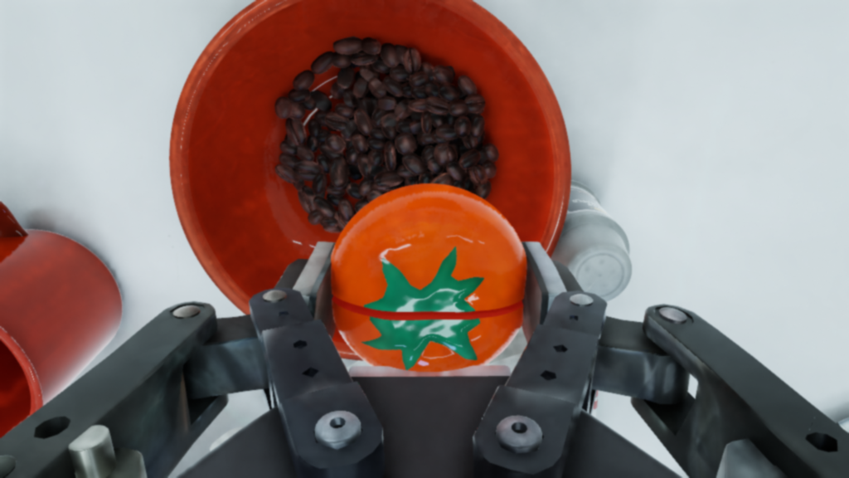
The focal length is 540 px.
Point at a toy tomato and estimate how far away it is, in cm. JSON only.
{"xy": [434, 295], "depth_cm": 14.0}
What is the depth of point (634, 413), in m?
0.330
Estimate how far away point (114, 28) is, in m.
0.252
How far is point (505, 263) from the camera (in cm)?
14.4
